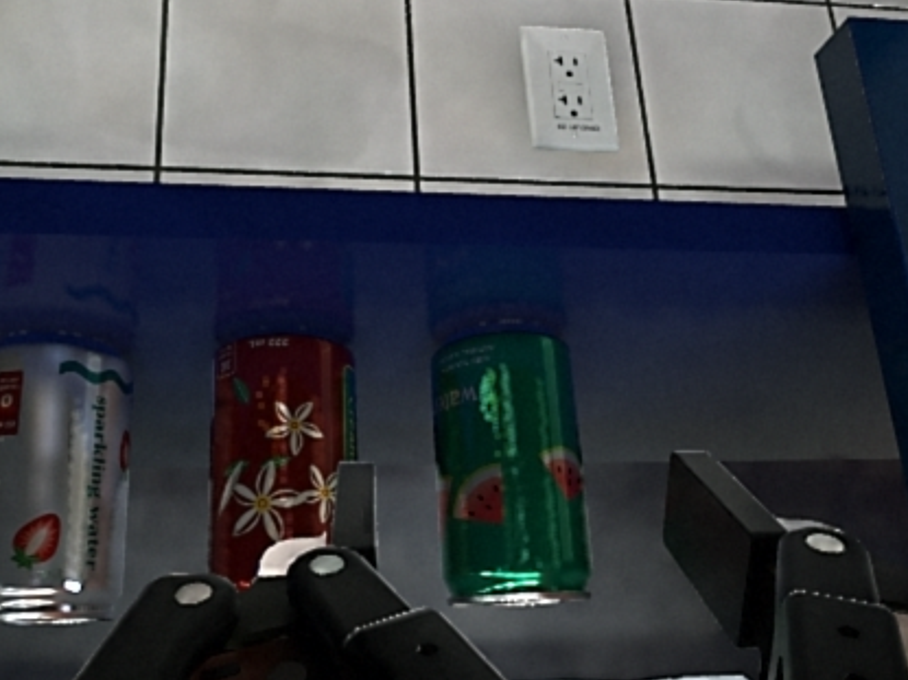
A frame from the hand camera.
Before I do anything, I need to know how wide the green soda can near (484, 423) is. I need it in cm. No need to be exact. 6
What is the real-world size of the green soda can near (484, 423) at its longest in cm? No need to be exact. 10
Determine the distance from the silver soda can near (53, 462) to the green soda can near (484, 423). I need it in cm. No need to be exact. 15
